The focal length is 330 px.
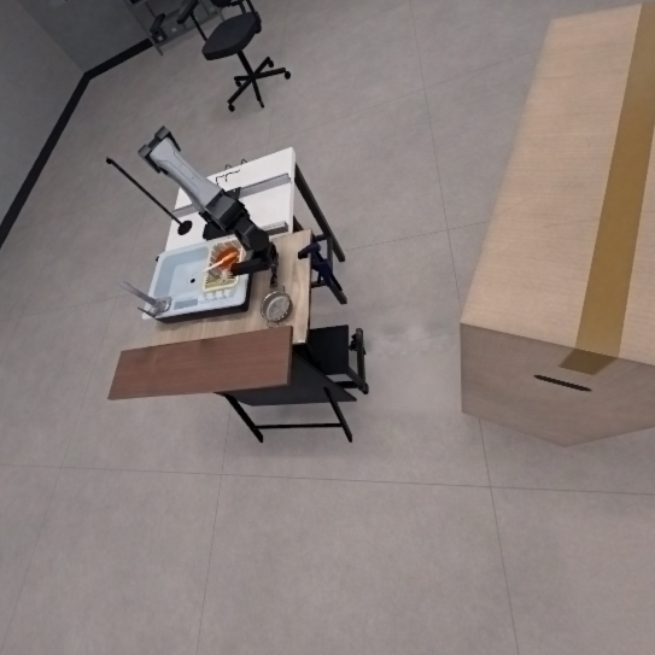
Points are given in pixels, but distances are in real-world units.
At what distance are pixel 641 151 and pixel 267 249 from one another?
0.80 metres

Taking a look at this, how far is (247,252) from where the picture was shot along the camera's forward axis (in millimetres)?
917

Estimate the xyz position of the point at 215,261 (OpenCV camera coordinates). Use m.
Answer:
(-0.378, -0.217, 1.070)

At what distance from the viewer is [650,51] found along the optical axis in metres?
0.63

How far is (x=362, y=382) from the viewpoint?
1481mm

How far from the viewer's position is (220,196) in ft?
2.75

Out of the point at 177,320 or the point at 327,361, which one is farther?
the point at 327,361

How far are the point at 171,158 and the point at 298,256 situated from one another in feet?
1.41

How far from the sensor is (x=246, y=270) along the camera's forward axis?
88.9 cm

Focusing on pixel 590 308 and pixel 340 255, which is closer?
pixel 590 308

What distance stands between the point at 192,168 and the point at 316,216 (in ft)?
2.75

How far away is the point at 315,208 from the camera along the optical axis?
60.13 inches

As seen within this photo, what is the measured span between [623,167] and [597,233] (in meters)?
0.14

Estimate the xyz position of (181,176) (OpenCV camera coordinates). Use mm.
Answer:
(-368, -373, 796)

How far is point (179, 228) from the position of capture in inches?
52.49

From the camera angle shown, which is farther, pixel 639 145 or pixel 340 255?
pixel 340 255

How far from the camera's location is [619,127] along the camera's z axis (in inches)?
23.33
